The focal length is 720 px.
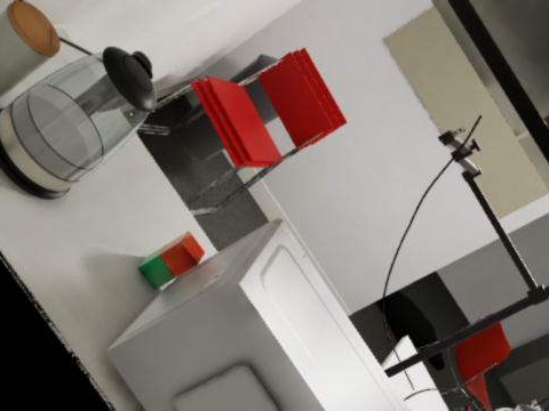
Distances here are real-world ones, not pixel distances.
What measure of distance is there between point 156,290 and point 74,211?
20.2cm

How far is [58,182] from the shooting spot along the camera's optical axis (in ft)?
3.596

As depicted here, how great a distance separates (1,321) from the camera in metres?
1.003

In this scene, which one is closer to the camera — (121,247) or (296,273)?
(296,273)

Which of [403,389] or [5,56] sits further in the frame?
[403,389]

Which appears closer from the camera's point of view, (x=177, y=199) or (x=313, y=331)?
(x=313, y=331)

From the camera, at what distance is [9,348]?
3.324ft

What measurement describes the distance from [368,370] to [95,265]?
1.557 feet

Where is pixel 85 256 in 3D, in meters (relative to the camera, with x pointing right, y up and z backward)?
(-0.300, -0.081, -1.138)

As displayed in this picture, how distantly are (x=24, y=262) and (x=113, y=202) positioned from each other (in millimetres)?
298

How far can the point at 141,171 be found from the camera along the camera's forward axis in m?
1.435

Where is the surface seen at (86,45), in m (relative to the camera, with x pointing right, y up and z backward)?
(-0.461, 0.394, -1.762)

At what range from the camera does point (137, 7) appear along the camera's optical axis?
5.691 feet

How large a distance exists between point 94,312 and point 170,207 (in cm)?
41.5

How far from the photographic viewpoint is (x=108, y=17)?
1645 mm

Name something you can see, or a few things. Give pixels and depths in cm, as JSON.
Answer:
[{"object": "kettle", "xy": [41, 146], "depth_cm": 104.8}, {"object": "red block", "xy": [177, 255], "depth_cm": 122.1}, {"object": "green block", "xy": [161, 276], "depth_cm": 124.1}]

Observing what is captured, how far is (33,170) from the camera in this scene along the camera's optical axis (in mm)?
1069

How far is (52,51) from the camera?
3.583 feet
